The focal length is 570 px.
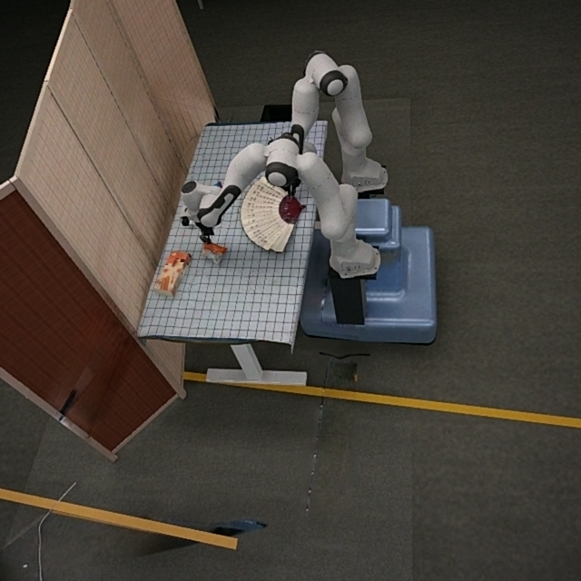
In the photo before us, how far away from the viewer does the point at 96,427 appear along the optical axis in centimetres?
276.8

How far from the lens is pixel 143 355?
8.916 ft

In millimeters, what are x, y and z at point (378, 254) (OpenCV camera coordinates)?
(390, -160, 2551)

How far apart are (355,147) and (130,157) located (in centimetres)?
109.2

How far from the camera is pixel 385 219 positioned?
8.679 feet

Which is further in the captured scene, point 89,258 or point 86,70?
point 86,70

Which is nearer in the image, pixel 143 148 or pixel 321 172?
pixel 321 172

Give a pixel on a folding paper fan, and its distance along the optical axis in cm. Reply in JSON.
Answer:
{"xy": [267, 237], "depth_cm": 269.8}

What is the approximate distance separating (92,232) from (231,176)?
1.974 ft

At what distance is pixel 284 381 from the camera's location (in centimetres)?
309.6

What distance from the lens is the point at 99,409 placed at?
8.888ft

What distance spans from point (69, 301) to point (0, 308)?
0.862 feet

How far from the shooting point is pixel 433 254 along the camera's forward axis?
308.7cm

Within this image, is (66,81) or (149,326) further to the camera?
(149,326)

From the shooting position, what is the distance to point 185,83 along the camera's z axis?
3475 millimetres

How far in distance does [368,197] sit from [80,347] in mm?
1505

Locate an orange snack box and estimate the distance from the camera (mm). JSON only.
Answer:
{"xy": [169, 288], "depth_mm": 2587}

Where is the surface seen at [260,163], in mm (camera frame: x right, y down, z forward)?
(-112, -466, 2106)

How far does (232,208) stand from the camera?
9.415 feet
